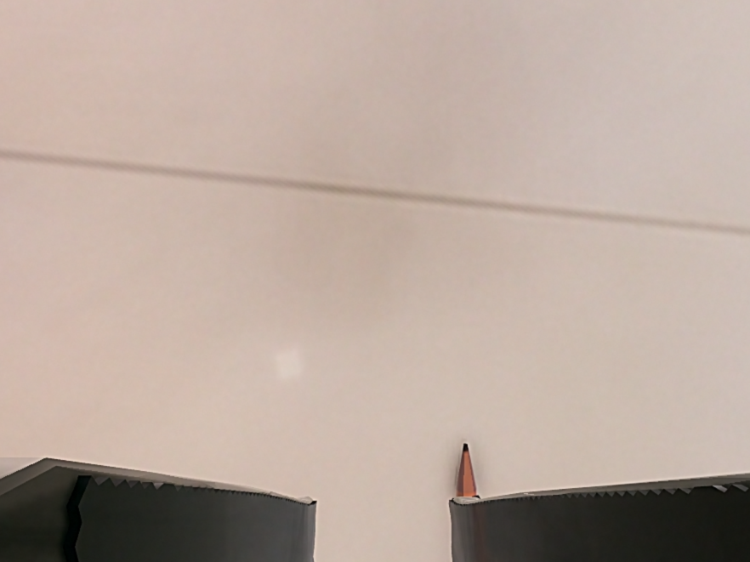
Along the direction of approach, how far does the pencil near x=467, y=474 lie ahead of the tips? Tell me briefly.

10.8 cm forward.

how much left or right till im lined up with the pencil near x=467, y=474
Tell me briefly.

About 3.7 cm to the right.

Is pixel x=464, y=447 inside 7.7 cm of the manipulator's finger tips?

no

